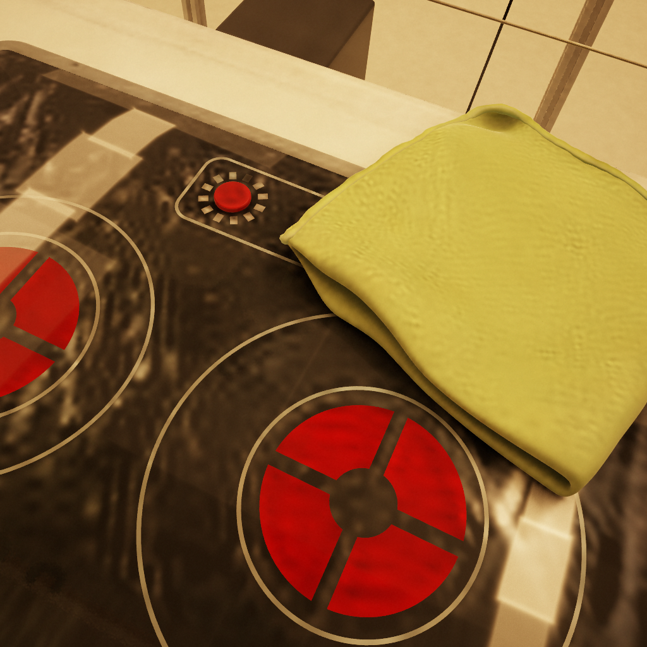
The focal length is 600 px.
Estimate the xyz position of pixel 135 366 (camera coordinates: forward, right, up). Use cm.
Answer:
(16.1, -5.0, -1.1)

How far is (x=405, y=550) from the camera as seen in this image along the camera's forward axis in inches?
5.53

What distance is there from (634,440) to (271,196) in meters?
0.127

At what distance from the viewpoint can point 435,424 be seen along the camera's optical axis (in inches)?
6.18

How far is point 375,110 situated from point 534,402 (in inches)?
5.11

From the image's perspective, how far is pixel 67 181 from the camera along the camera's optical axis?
0.632ft

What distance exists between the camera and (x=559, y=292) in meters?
0.167

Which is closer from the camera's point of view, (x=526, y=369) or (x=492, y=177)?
(x=526, y=369)

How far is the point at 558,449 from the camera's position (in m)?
0.139

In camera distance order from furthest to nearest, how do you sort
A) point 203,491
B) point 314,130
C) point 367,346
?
point 314,130, point 367,346, point 203,491

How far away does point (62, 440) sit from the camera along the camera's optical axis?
15.0cm

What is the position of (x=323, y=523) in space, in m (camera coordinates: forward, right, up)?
(0.143, 0.000, -0.048)

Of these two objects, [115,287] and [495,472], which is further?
[115,287]

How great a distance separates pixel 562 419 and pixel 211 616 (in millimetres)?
92

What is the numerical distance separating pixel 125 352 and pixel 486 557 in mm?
106

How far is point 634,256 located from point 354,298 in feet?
0.270

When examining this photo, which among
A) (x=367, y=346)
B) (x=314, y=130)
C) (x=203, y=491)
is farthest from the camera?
(x=314, y=130)

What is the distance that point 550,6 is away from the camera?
1.454 meters

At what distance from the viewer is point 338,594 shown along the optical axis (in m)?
0.135

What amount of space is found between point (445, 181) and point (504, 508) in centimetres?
9.8

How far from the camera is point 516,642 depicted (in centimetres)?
13.2

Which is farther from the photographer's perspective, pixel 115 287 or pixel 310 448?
pixel 115 287

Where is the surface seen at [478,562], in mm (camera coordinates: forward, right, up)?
(140, 36, -56)
